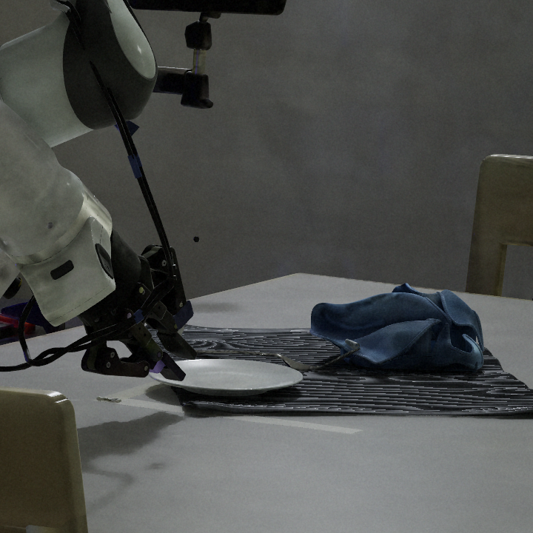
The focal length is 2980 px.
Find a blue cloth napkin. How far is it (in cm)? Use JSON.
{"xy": [446, 339], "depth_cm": 279.6}
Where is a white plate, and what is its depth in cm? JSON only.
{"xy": [209, 371], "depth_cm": 273.5}
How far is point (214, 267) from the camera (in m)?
4.456
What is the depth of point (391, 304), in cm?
283.0
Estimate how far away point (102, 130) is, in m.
4.546
